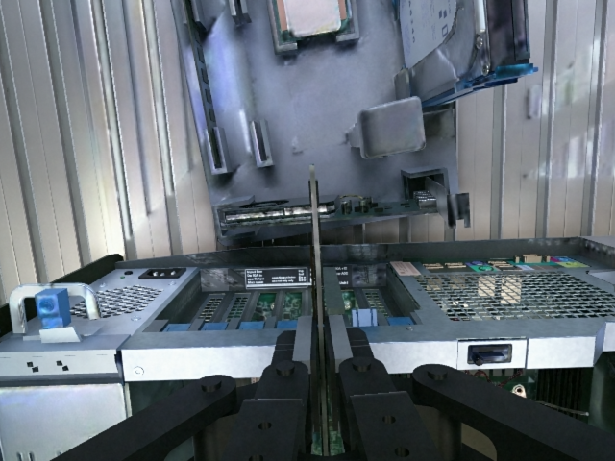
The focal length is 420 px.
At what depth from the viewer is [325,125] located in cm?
34.2

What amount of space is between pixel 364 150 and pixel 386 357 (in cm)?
10.3

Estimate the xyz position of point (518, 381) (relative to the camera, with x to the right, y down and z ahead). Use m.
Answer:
(0.184, 0.132, 0.364)

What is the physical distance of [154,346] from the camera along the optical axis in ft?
0.672

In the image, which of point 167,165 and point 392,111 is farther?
point 167,165

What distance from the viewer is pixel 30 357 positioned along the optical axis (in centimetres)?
20.1

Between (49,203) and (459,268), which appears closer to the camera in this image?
(459,268)

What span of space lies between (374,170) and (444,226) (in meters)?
0.080

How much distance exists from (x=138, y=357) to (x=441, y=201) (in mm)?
182

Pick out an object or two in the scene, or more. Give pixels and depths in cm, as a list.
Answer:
- ram stick (203, 86): 31.3 cm
- circuit card (450, 206): 22.2 cm
- memory module (315, 231): 13.0 cm

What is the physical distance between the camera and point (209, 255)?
0.348m

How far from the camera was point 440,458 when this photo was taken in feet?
0.222

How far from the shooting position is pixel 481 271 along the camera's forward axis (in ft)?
1.049

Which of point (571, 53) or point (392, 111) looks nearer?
point (392, 111)

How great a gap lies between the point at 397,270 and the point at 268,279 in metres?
0.104

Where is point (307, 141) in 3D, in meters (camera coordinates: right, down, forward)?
(0.000, -0.073, 0.344)

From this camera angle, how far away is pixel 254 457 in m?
0.071

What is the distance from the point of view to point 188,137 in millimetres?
349
